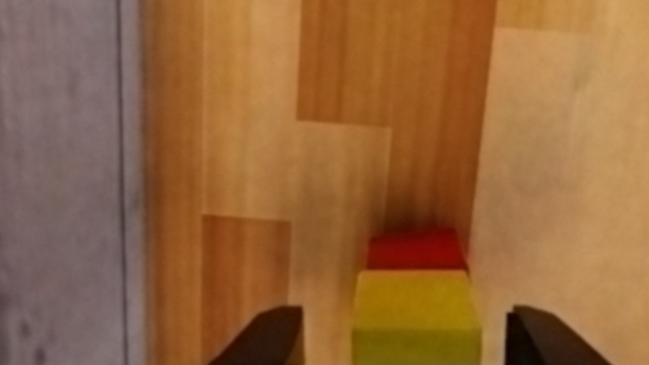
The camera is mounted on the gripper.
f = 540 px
What planar move lines the claw up with the red block at 430,244, no forward motion in inches? Tell me briefly. -> It needs 0.3in to the right and 0.6in up.
I need the approach-axis distance from the fingertips to the red block at 430,244. Report lengths in inches. Tell me briefly. -> Roughly 1.1in.
